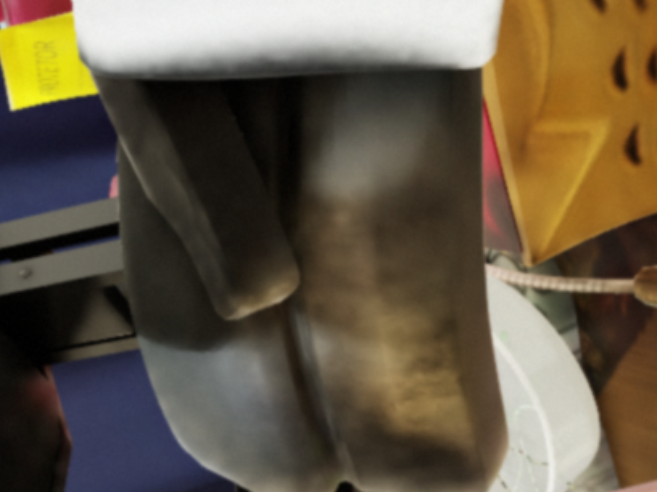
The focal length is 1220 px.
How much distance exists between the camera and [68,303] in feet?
0.617

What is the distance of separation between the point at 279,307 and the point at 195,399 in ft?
0.041

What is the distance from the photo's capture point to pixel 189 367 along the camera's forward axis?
0.337ft

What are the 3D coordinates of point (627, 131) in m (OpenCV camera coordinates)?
(0.075, -0.029, 0.307)

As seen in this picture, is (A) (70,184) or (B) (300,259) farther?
(A) (70,184)

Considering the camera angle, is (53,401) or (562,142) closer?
(53,401)

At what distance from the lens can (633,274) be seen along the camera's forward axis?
1.350ft

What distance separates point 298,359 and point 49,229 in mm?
101

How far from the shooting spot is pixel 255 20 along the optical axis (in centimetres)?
6.8

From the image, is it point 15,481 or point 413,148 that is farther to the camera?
point 15,481

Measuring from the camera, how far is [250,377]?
0.101 metres

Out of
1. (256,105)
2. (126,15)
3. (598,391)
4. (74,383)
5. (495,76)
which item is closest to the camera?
(126,15)

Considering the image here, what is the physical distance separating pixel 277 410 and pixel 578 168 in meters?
0.216

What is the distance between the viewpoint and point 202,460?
0.118 m

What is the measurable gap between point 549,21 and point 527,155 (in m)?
0.033

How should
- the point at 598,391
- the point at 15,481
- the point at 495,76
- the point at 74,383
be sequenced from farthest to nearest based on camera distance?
the point at 74,383 > the point at 598,391 > the point at 495,76 > the point at 15,481

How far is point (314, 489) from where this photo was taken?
11.7 cm

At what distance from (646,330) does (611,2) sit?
146 mm

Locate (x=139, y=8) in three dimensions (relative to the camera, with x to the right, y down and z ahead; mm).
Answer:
(-11, -13, 68)

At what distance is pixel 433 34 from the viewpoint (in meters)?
0.069

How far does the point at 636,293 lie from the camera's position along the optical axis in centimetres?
35.4

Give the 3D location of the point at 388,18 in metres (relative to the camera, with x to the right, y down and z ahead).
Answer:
(0.003, -0.013, 0.068)
